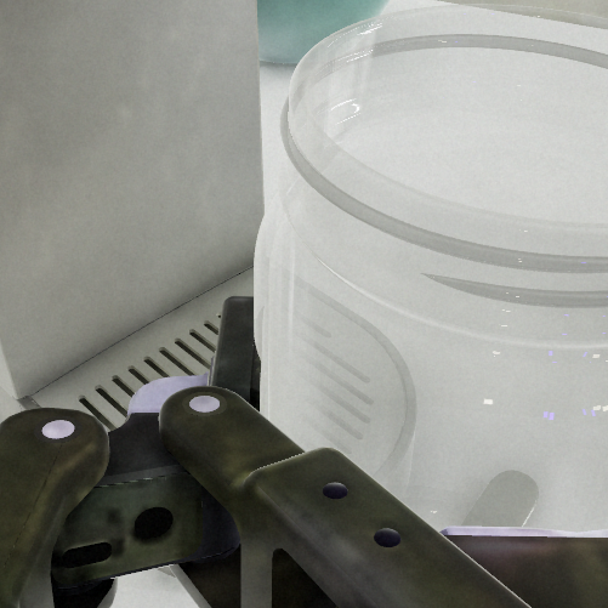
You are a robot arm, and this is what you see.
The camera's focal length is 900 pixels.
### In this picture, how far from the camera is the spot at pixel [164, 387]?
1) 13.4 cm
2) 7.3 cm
1

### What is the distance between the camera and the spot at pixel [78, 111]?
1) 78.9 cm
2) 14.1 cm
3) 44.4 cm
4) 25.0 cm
4

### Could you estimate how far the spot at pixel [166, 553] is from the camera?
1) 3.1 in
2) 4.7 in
2

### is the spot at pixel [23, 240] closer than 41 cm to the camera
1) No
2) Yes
2

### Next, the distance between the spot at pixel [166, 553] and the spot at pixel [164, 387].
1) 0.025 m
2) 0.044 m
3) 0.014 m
1

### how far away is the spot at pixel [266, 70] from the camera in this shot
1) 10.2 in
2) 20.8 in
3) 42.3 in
2

